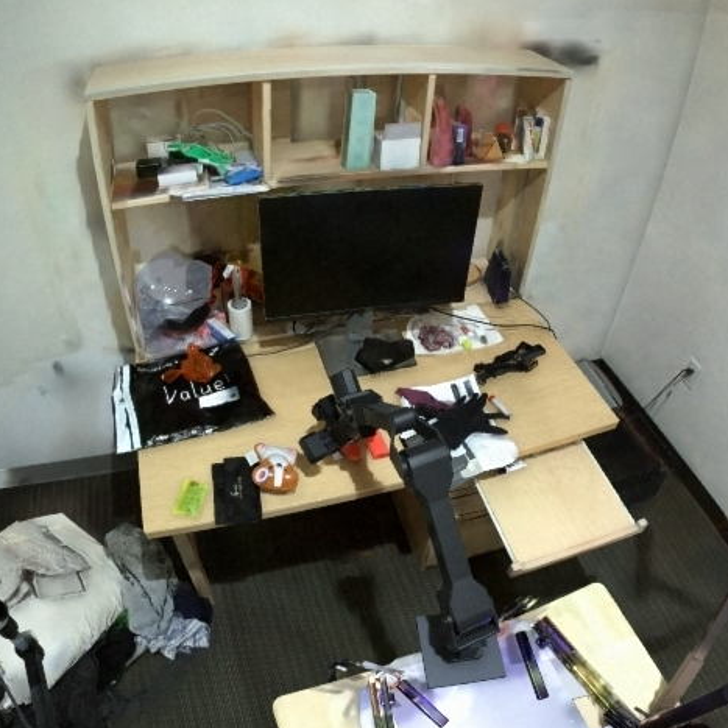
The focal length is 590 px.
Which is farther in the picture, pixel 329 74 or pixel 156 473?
pixel 156 473

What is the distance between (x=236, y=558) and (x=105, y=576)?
0.494m

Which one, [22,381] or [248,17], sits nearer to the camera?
[248,17]

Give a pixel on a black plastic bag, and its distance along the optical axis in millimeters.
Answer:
(142, 413), 1403 millimeters

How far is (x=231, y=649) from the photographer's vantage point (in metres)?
1.714

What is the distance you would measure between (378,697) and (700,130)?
6.686ft

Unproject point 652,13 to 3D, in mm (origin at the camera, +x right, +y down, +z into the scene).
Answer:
(939, -1134, 1512)

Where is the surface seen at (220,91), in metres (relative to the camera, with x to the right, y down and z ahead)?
(-0.369, -0.681, 1.342)

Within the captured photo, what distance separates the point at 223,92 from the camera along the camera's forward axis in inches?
53.04

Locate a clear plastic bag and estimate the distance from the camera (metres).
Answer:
(155, 295), 1.514 metres

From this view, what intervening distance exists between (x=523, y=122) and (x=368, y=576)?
153.7cm

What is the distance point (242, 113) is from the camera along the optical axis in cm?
140.0

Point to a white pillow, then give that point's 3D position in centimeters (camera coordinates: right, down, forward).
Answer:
(63,646), at (-81.9, 77.7, 133.6)

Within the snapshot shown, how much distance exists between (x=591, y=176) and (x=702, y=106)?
1.672ft

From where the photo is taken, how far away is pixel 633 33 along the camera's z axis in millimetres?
1552

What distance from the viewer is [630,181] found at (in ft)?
6.502

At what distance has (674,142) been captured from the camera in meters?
1.907

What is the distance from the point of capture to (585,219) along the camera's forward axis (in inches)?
80.46

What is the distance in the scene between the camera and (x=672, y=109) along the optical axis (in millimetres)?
1803

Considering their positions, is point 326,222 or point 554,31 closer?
point 326,222

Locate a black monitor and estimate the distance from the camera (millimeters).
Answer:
(406, 228), 1367 millimeters
